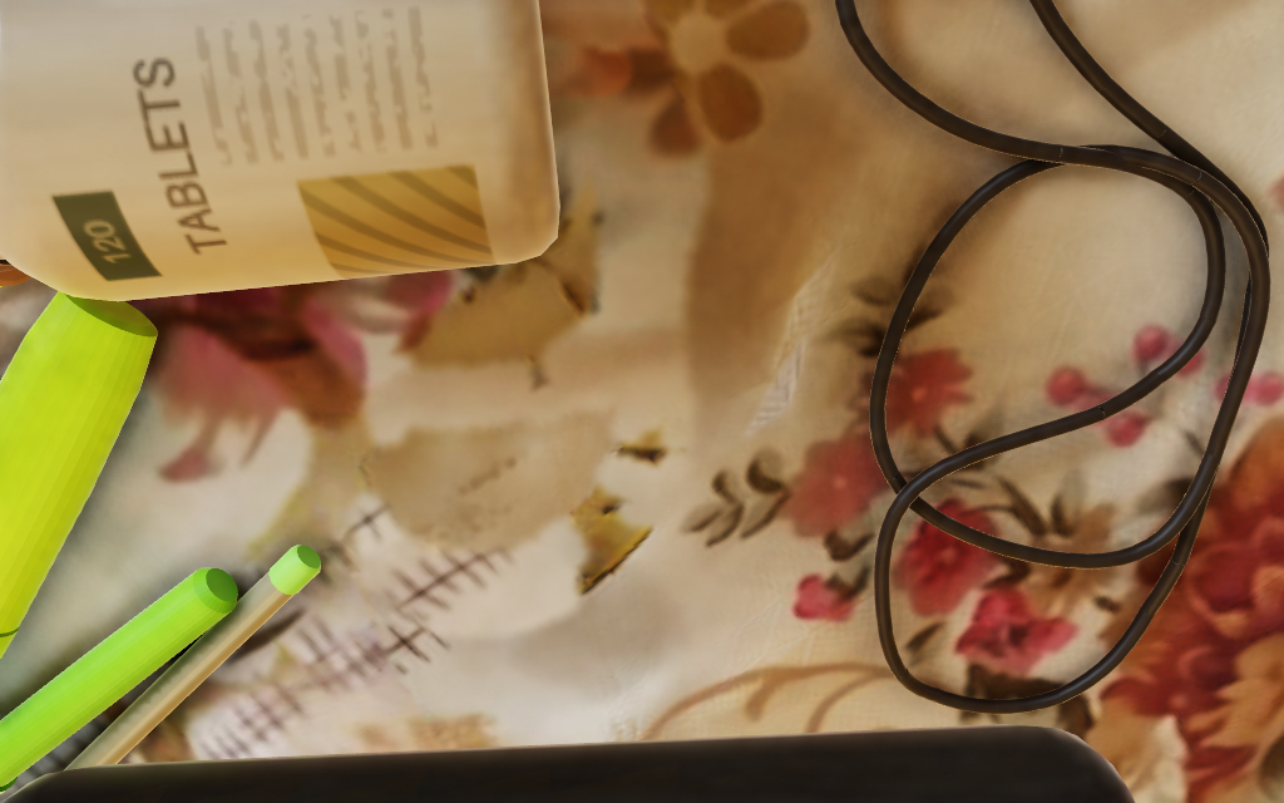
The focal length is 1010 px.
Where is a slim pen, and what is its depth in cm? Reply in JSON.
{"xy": [265, 599], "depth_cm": 20.7}
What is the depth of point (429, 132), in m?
0.135
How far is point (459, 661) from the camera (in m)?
0.228
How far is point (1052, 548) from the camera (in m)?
0.230
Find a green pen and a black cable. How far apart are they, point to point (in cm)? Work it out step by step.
Green pen: at (201, 607), depth: about 20.3 cm
Black cable: at (1189, 515), depth: about 21.6 cm
Gap across the image: about 20.7 cm
Depth gap = 21.6 - 20.3 = 1.3 cm
Straight-line distance = sqrt(gap across the image^2 + depth gap^2) = sqrt(20.7^2 + 1.3^2) = 20.7 cm
